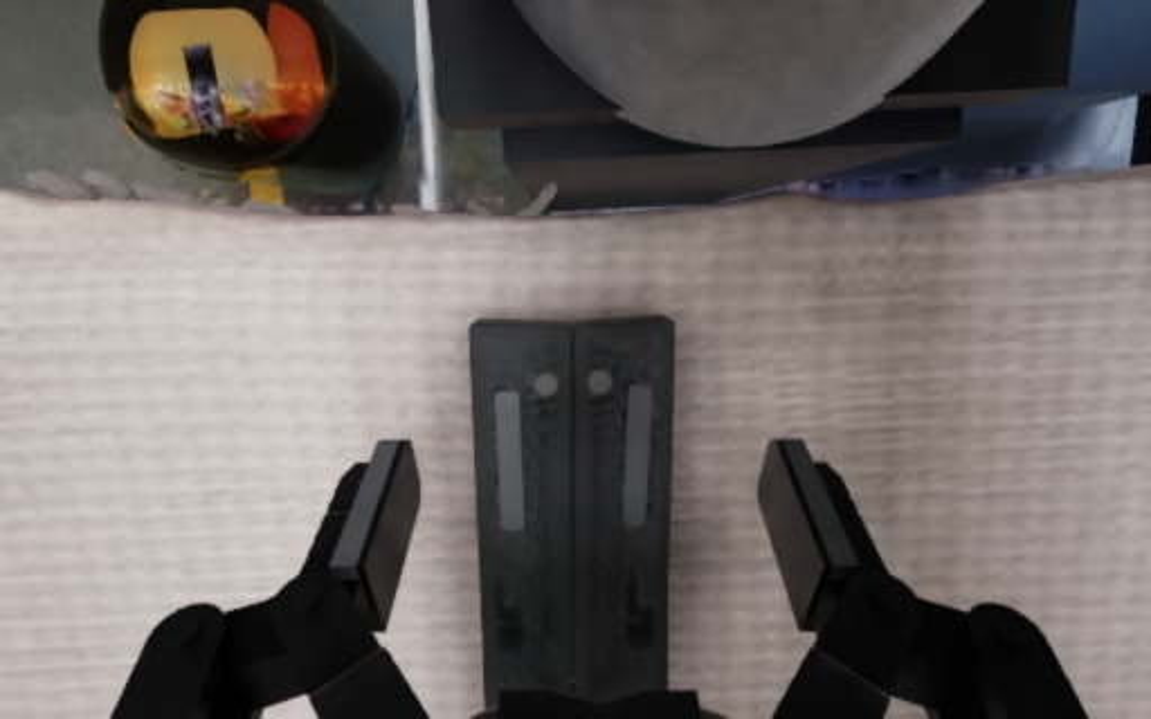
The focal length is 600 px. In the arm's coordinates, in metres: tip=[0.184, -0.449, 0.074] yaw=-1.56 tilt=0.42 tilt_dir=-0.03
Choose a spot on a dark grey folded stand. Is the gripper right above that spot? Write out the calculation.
Dark grey folded stand: pixel (612, 446)
Spot straight below the gripper: (585, 416)
Gap right in the picture ~ 0.008 m
Gap up in the picture ~ -0.009 m
Picture right, in the arm's axes = (cos(yaw), sin(yaw)) = (cos(-1.56), sin(-1.56)) = (0.011, -1.000)
Picture up, in the arm's axes = (-sin(yaw), cos(yaw)) = (1.000, 0.011)
Move = gap right * picture right + gap up * picture up = 0.008 * (0.011, -1.000) + (-0.009) * (1.000, 0.011) = (-0.009, -0.008) m
Goal = tip + move = (0.184, -0.449) + (-0.009, -0.008) = (0.175, -0.457) m
Distance to move = sqrt((-0.009)**2 + (-0.008)**2) = 0.012 m
Lined up (within 0.02 m)? 0.012 < 0.02, so yes
